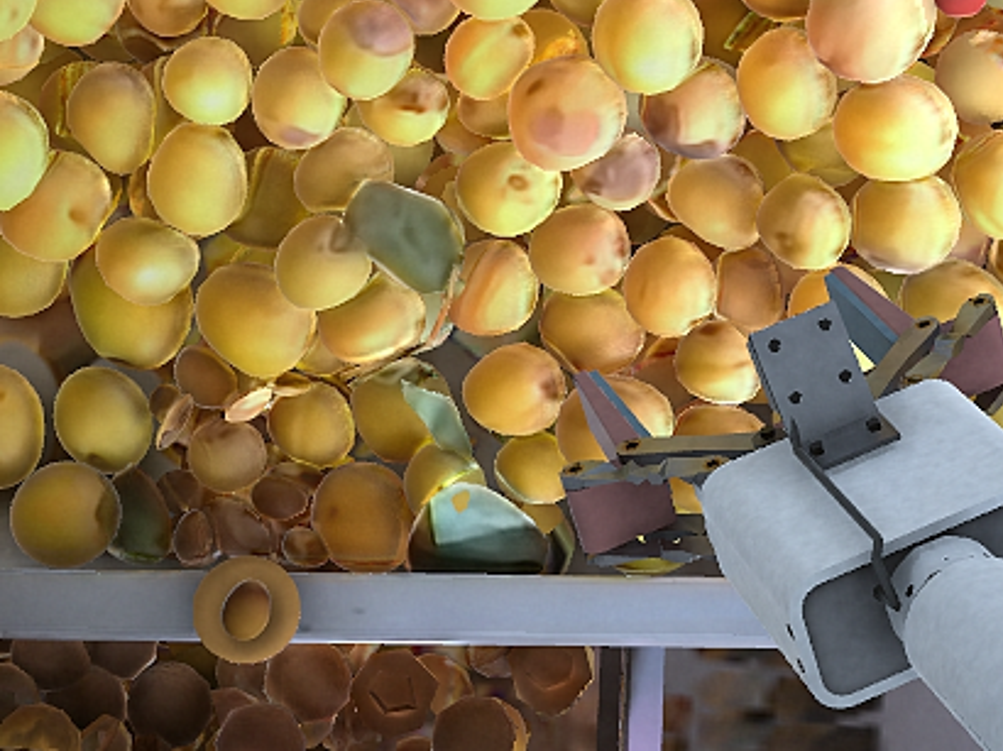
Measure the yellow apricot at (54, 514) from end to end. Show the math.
Physical size ≈ 3.8 cm
Opposite edges: (9, 514), (121, 514)
Size in the image = 121 - 9 = 112 px
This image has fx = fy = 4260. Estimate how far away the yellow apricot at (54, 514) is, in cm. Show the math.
Depth = focal length · physical size / size in the image = 4260 · 3.8 / 112 = 144.5 cm
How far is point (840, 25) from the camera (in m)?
1.397
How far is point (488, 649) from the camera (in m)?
1.766
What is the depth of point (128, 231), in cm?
144.6
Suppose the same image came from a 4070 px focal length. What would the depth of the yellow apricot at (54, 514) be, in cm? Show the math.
Depth = focal length · physical size / size in the image = 4070 · 3.8 / 112 = 138.1 cm
